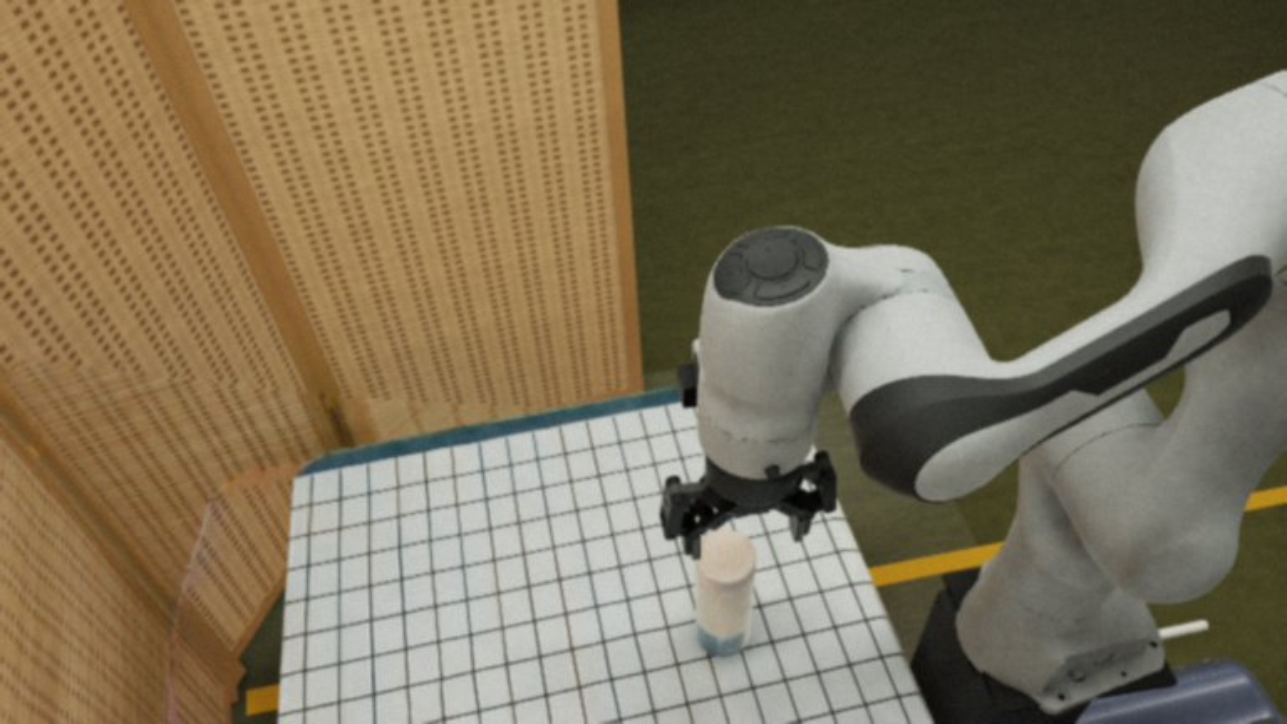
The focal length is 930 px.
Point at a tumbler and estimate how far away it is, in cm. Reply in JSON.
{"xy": [729, 614], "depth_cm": 99.7}
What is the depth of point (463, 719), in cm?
103.9
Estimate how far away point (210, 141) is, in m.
1.471
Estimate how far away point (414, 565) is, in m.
1.174
